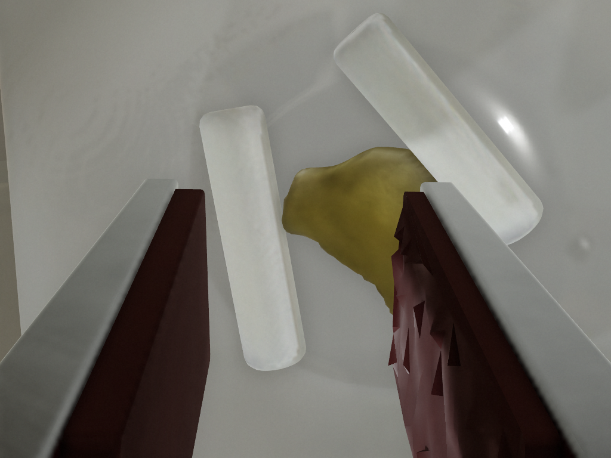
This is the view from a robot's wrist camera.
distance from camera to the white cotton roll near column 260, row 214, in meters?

0.104

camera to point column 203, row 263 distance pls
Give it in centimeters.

7.6

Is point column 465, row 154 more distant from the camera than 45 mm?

yes

